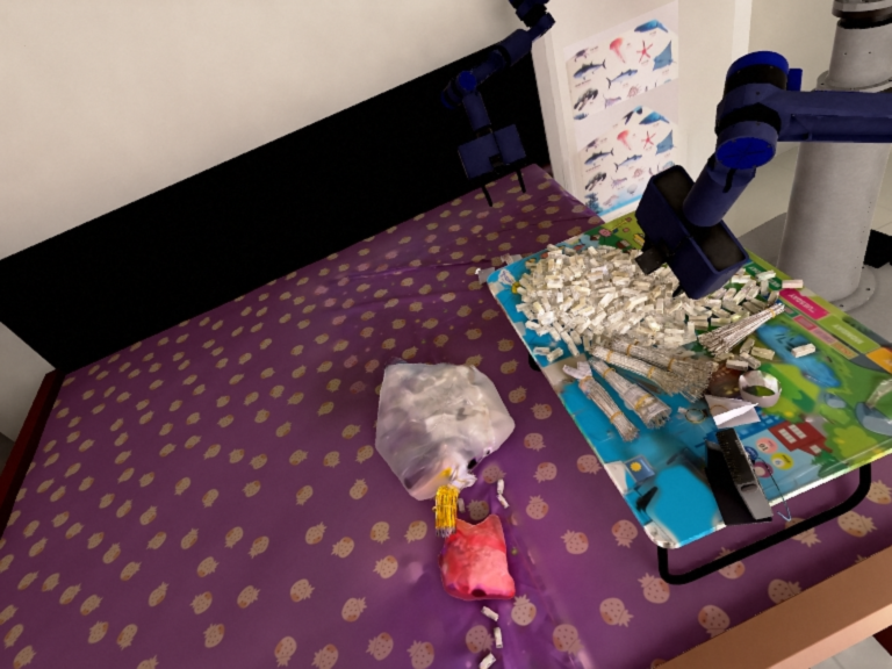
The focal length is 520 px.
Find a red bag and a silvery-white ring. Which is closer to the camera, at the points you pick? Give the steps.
Red bag: at (486, 567), depth ≈ 86.8 cm
Silvery-white ring: at (746, 379), depth ≈ 69.8 cm
Comparison: 69.8 < 86.8
Closer to the camera: silvery-white ring
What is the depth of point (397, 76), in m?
1.666
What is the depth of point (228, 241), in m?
1.779
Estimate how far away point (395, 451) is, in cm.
105.0
